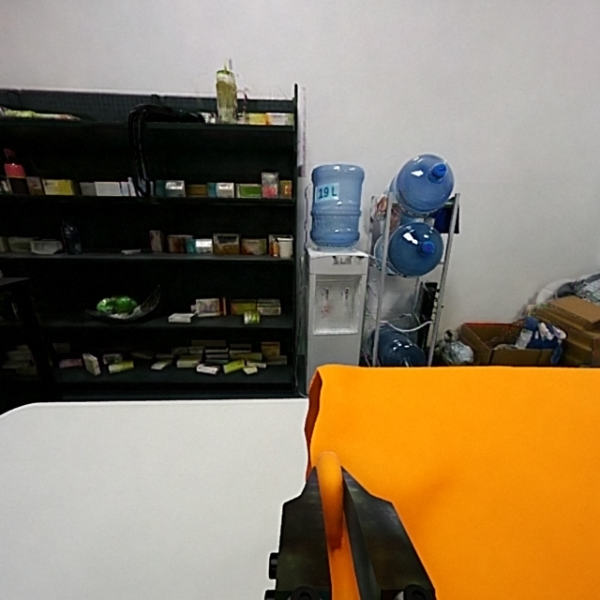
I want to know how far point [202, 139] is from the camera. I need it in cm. Looking through the camera, point [202, 139] is about 134.2 cm away.
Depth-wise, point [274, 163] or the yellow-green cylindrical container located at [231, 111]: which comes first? Of the two, point [274, 163] and the yellow-green cylindrical container located at [231, 111], the one nearest the camera is the yellow-green cylindrical container located at [231, 111].
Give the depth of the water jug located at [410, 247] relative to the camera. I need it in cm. The photo places the water jug located at [410, 247] at a depth of 131.8 cm.
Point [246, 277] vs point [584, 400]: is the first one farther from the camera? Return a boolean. true
